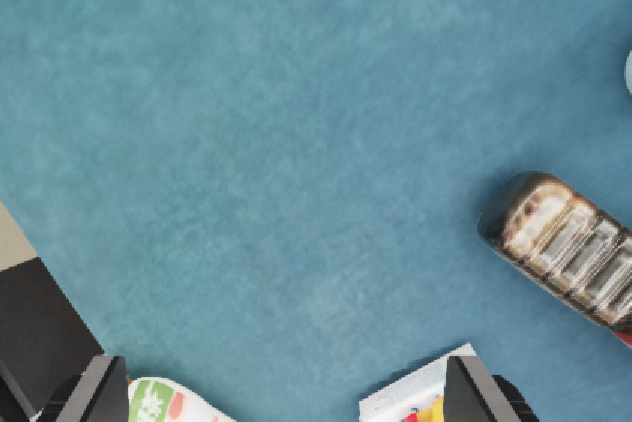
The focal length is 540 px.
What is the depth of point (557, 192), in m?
0.37
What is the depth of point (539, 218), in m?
0.37
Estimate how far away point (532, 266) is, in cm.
37.6
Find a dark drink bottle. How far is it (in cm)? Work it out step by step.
Position in the image: (530, 218)
Edges: (563, 303), (621, 222)
Apparent size = √((621 − 563)² + (303 − 222)²) = 100 px
Physical size ≈ 6.7 cm
Depth = focal length × physical size ÷ apparent size = 540 × 6.7 ÷ 100 = 36.2 cm
